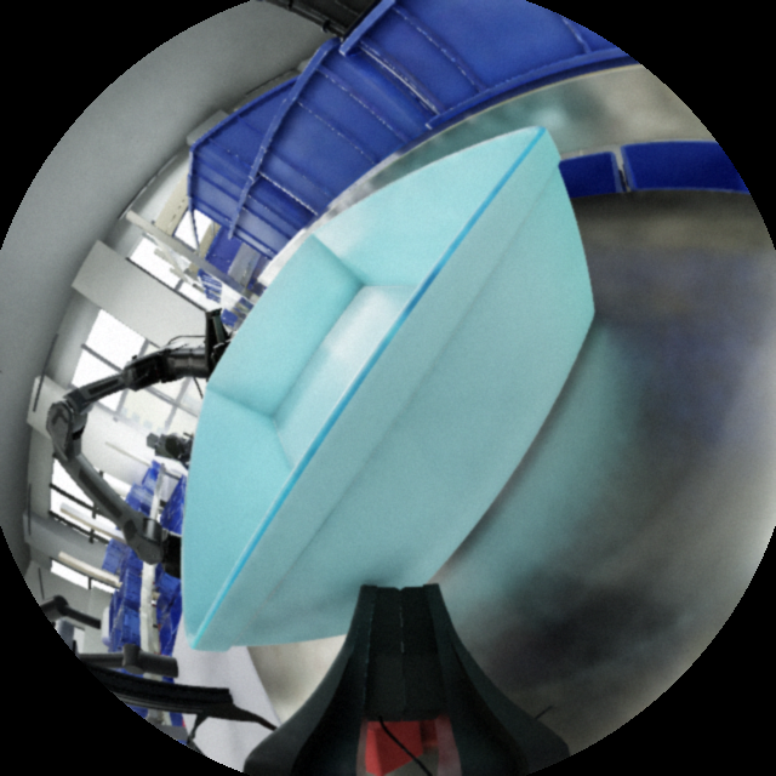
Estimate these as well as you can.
> For a student exercise: find the displacement, in the gripper frame, from the fingertips to the point at [561, 423]. I need it in cm.
right by 8.1, up by 4.9, forward by 4.3
> What is the two-direction offset between the gripper axis and the point at [484, 508] (cm)?
right by 4.0, up by 1.3
> Along the gripper's pointing direction, how far is the fingertip plane from the point at [395, 241] (cm)?
17.2
> How far ahead, along the approach direction, is the point at [484, 508] from the gripper fingers (cm)?
3.1
